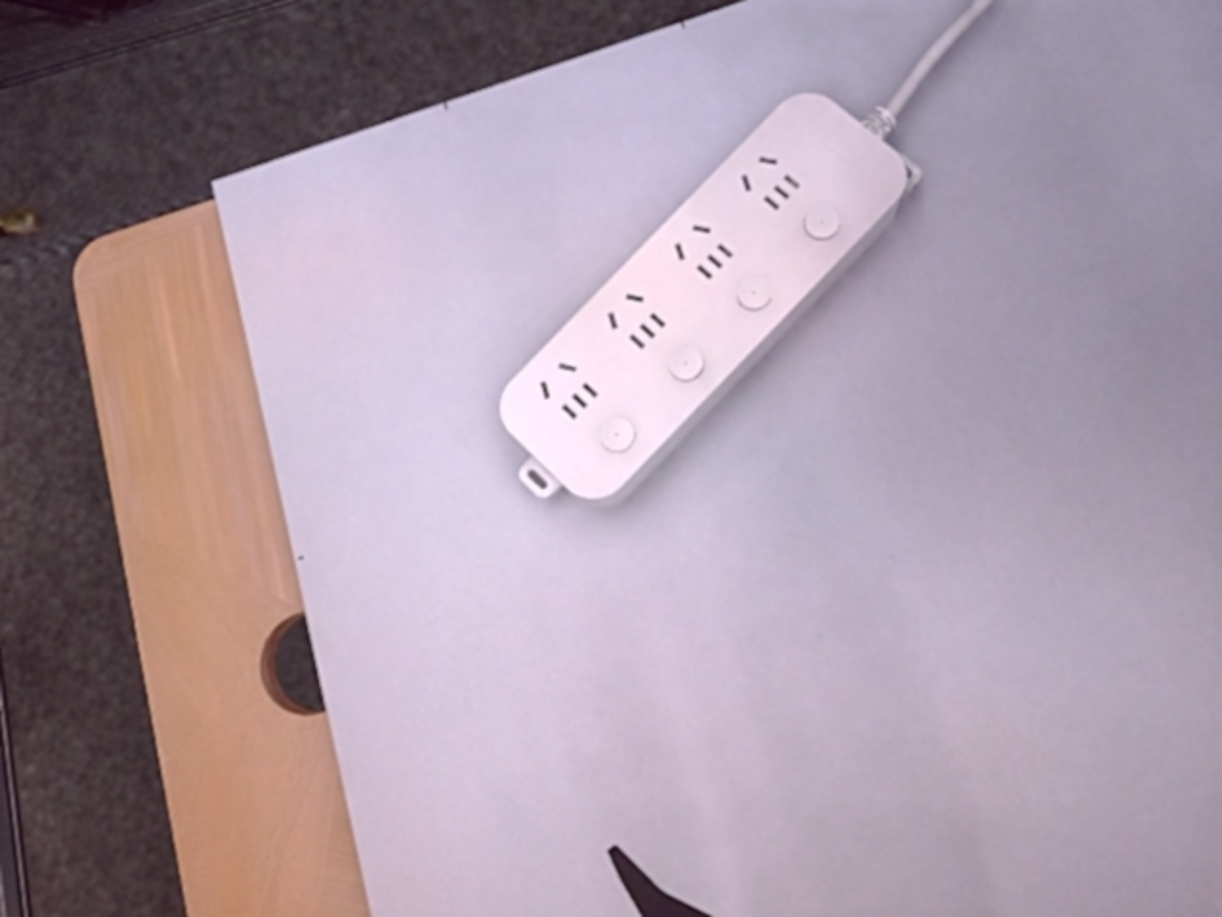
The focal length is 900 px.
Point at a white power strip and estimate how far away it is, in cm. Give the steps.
Pixel: (751, 213)
Endpoints: (648, 241), (763, 353)
Size in pixels = √((763 - 648)² + (353 - 241)²) = 161 px
Actual size ≈ 7.1 cm
Depth = focal length · actual size / size in pixels = 900 · 7.1 / 161 = 39.7 cm
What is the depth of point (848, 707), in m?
0.383
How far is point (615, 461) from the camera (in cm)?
38.0
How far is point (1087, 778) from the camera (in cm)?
36.8
